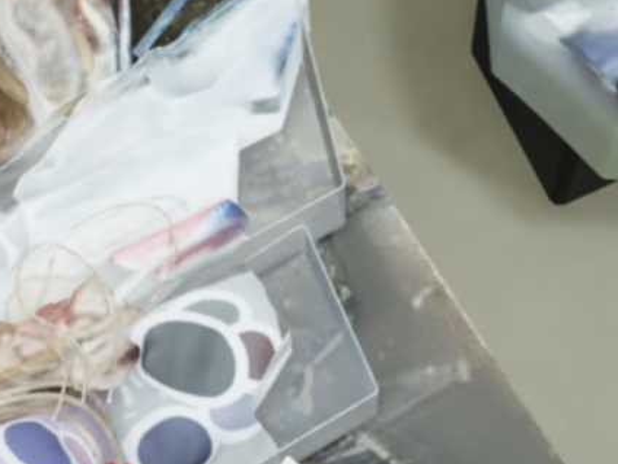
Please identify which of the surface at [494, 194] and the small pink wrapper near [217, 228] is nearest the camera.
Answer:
the small pink wrapper near [217, 228]
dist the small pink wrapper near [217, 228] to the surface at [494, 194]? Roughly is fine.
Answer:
86cm
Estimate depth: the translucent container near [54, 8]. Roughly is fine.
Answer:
108cm
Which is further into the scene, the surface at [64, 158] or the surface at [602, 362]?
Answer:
the surface at [602, 362]
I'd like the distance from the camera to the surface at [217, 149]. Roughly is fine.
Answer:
109cm
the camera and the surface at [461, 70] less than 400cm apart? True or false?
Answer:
true
